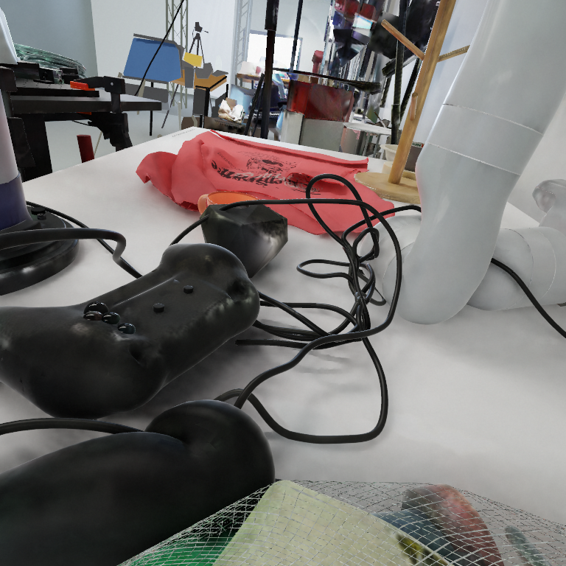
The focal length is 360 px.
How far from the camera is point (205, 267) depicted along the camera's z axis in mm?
220

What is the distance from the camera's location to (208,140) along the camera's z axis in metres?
0.81

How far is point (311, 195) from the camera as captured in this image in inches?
22.04

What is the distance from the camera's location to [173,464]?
0.12m

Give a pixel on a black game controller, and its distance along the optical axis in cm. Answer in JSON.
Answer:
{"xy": [107, 373], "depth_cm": 15.0}

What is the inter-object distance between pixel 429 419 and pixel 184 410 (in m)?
0.15

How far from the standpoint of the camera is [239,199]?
0.40 meters

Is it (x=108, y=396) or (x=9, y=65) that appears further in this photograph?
(x=9, y=65)

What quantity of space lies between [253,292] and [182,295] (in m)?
0.04

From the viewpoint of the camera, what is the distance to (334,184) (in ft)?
2.06

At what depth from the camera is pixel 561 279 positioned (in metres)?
0.32

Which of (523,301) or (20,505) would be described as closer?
(20,505)

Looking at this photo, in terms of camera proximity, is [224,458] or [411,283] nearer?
[224,458]

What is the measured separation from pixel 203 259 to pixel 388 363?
0.14m

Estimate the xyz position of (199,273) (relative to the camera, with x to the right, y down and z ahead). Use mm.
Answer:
(-51, -6, 219)

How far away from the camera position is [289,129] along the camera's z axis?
5.121ft

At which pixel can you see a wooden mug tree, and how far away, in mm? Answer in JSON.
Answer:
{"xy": [388, 185], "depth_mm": 661}

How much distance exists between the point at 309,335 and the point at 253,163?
0.49 m

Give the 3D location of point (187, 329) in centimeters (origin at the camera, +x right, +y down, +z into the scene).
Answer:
(-4.7, 2.3, 17.8)
